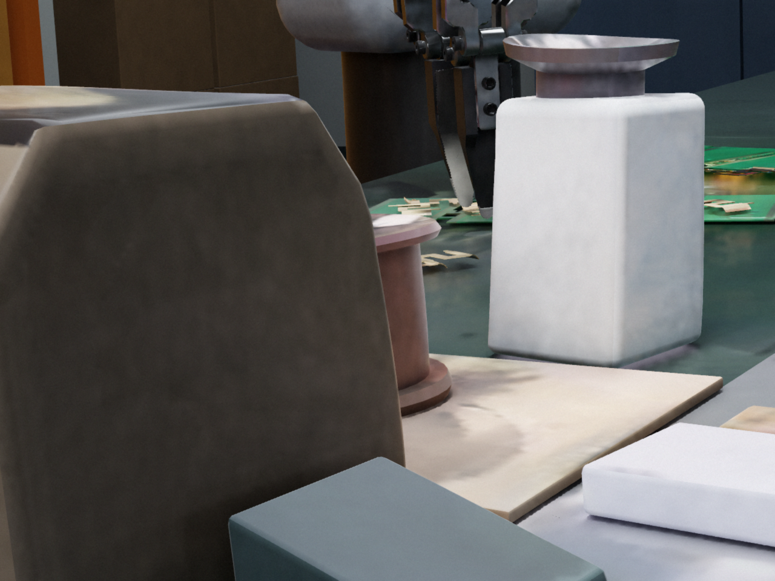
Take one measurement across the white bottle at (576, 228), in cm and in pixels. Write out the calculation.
True size ~ 6.3 cm
Endpoints: (492, 227), (704, 232)
Size in the image = sqrt((704 - 492)**2 + (232 - 227)**2) = 212 px
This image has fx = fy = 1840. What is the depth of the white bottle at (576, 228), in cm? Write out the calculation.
Distance from the camera = focal length * true size / size in the image = 1840 * 6.3 / 212 = 54.7 cm
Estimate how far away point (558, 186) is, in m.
0.529
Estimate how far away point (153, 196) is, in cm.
33.4
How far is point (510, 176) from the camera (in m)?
0.541
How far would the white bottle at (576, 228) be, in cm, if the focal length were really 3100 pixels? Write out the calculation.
Distance from the camera = focal length * true size / size in the image = 3100 * 6.3 / 212 = 92.1 cm
